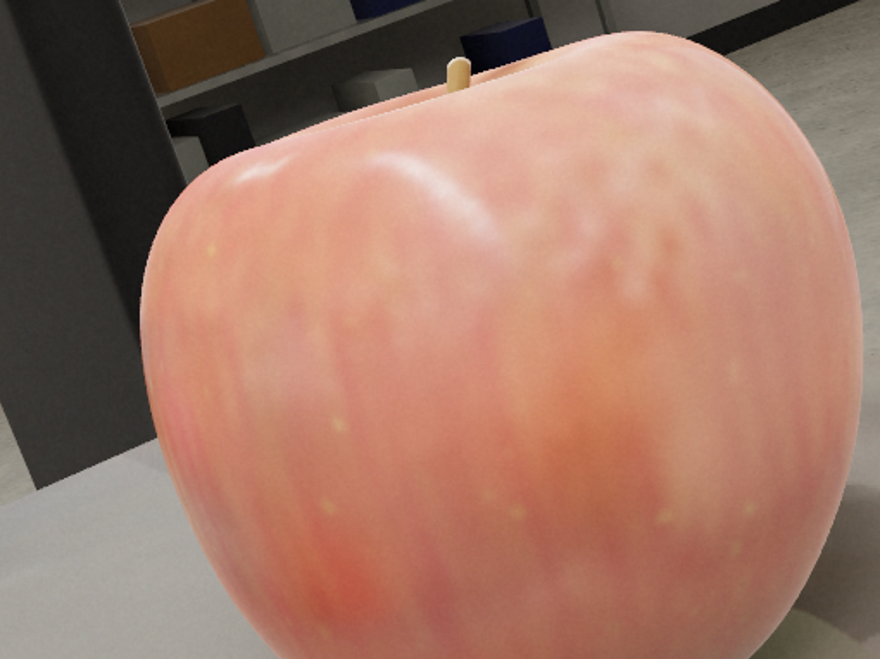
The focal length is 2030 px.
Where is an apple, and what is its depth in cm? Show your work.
Location: (592, 426)
Edge pixels: (193, 529), (855, 264)
Span in the image = √((855 − 193)² + (529 − 264)²) = 713 px
True span ≈ 7.3 cm
Distance = focal length × true span ÷ span in the image = 2030 × 7.3 ÷ 713 = 20.8 cm
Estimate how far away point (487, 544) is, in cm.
19.3
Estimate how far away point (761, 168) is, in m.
0.20
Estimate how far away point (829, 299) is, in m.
0.20
